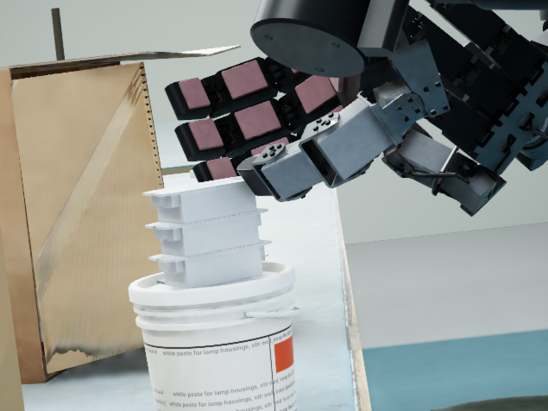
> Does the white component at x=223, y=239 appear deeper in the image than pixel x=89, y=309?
No
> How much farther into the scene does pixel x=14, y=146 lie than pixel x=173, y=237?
About 0.26 m
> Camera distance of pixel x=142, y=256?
About 1.44 m
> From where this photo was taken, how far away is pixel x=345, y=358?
About 1.43 m
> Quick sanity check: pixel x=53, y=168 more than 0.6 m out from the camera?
Yes
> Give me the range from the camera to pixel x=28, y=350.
About 1.47 m
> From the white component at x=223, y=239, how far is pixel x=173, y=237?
About 0.04 m
